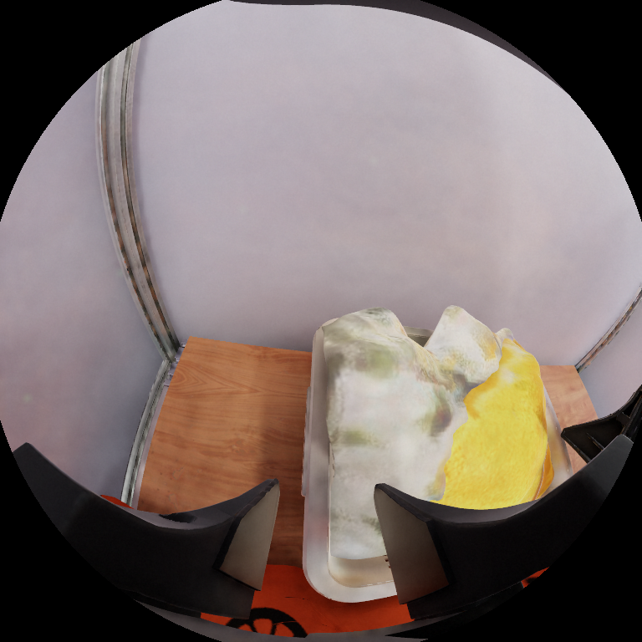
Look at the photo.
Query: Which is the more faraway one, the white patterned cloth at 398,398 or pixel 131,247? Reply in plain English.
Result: It's pixel 131,247.
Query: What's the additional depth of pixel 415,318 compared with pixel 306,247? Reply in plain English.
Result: Around 7.2 centimetres, I think.
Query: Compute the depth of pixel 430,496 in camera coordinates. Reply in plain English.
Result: It's roughly 11.2 centimetres from the lens.
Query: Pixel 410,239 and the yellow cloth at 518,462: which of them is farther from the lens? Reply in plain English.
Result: Pixel 410,239 is farther.
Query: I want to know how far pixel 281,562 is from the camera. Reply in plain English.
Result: About 13.8 centimetres from the camera.
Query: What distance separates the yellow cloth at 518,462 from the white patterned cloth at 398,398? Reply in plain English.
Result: Around 12.1 centimetres, point to point.
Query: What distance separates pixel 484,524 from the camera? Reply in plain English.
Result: The depth is 2.6 centimetres.
